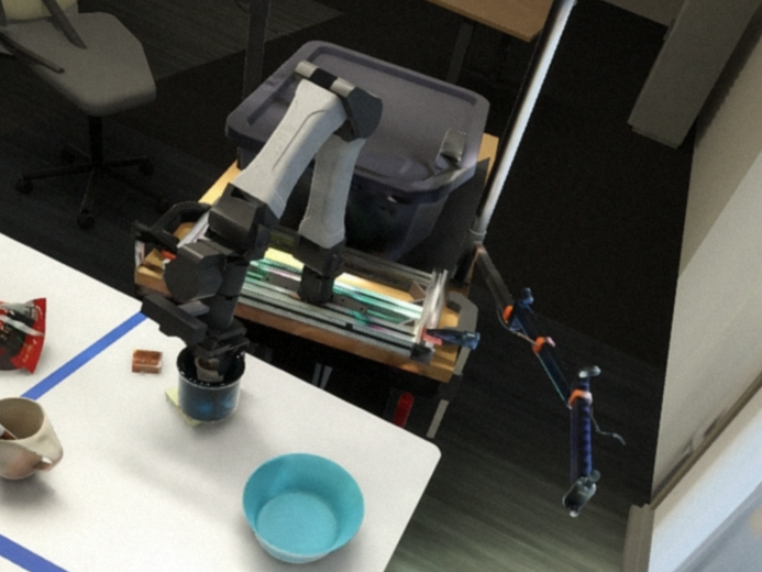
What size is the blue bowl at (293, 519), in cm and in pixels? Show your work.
True span ≈ 16.2 cm
Opposite edges: (254, 530), (352, 477)
Apparent span = √((352 - 254)² + (530 - 477)²) = 111 px
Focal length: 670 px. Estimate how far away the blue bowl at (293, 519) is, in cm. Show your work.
Depth = focal length · true span / apparent span = 670 · 16.2 / 111 = 97.8 cm
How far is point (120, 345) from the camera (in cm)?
116.7
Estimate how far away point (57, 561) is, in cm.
86.7
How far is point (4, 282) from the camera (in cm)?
120.4
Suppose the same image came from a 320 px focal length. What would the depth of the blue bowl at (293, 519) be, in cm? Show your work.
Depth = focal length · true span / apparent span = 320 · 16.2 / 111 = 46.7 cm
